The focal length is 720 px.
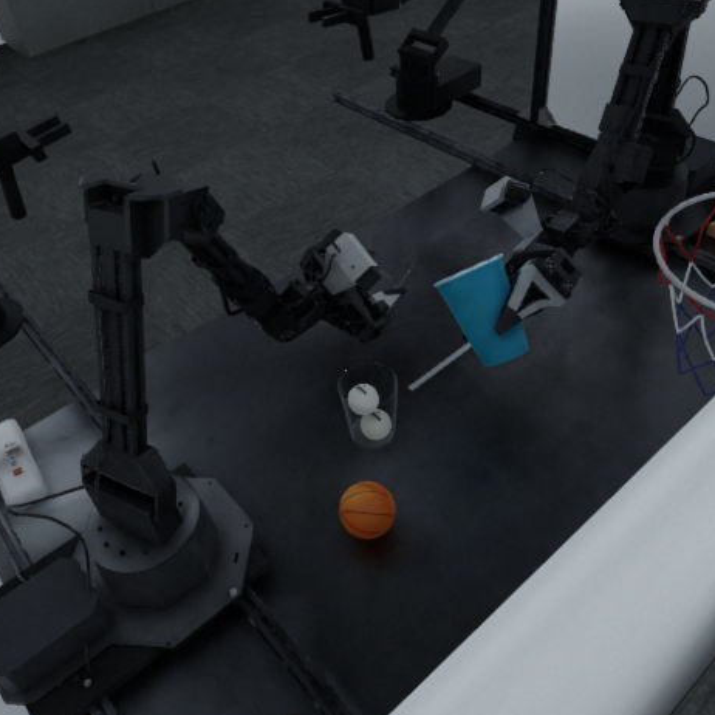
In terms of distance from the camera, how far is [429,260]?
47.39 inches

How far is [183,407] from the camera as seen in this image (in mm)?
1018

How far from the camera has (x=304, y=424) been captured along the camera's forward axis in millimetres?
980

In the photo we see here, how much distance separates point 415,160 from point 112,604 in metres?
2.345

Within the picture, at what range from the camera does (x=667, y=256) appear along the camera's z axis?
3.818 ft

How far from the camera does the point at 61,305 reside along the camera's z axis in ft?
7.774

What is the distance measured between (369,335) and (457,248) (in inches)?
12.85

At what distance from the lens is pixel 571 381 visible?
998 mm

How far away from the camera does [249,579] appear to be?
805 mm

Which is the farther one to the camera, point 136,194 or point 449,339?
point 449,339

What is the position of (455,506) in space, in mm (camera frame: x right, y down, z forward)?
(115, 175, 877)

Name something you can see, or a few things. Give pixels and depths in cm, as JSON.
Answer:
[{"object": "blue cup", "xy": [472, 302], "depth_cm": 84.9}, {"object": "small basketball", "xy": [362, 519], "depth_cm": 81.5}]

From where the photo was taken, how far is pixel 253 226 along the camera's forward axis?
2.599 m

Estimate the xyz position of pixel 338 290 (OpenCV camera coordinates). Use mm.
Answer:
(-25, -87, 924)

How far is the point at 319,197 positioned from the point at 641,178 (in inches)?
74.95

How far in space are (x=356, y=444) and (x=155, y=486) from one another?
0.317 metres

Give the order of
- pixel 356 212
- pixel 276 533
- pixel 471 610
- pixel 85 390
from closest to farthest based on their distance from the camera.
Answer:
pixel 471 610, pixel 276 533, pixel 85 390, pixel 356 212

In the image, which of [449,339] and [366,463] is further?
[449,339]
